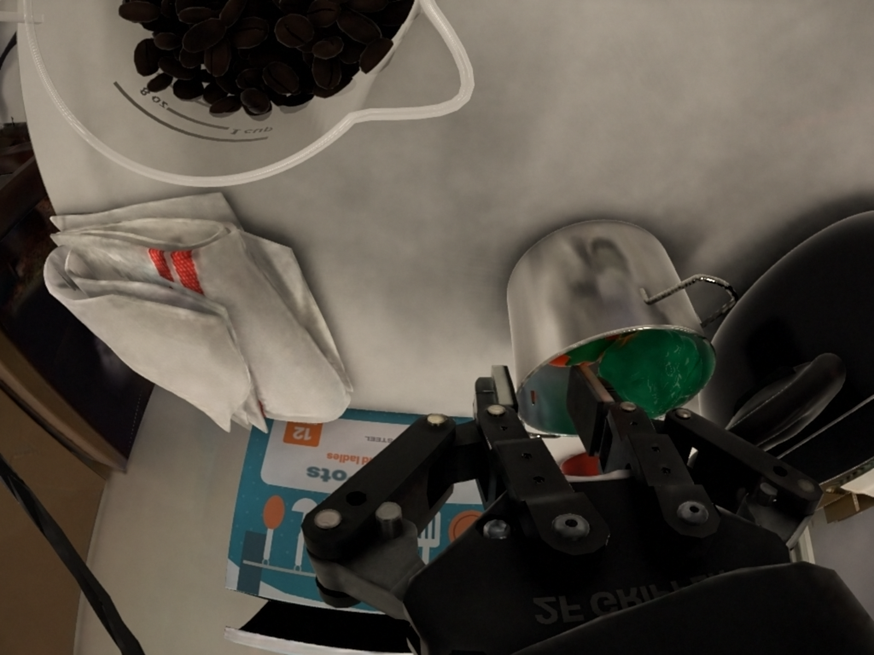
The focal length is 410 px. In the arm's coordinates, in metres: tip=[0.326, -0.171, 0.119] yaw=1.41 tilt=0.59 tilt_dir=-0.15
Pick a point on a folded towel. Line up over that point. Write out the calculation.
Folded towel: at (269, 299)
Going straight down, the gripper lands at: (530, 334)
Gap right in the image ~ -0.129 m
Gap up in the image ~ 0.003 m
Image right, in the arm's axes = (cos(yaw), sin(yaw)) = (cos(1.41), sin(1.41)) = (0.160, 0.987)
Image up, in the arm's axes = (-sin(yaw), cos(yaw)) = (-0.987, 0.160)
Move = gap right * image right + gap up * image up = -0.129 * (0.160, 0.987) + 0.003 * (-0.987, 0.160) = (-0.024, -0.127) m
Target = tip + move = (0.326, -0.171) + (-0.024, -0.127) = (0.302, -0.298) m
Distance to move = sqrt((-0.024)**2 + (-0.127)**2) = 0.129 m
Already lined up (within 0.02 m)? 0.129 >= 0.02, so no
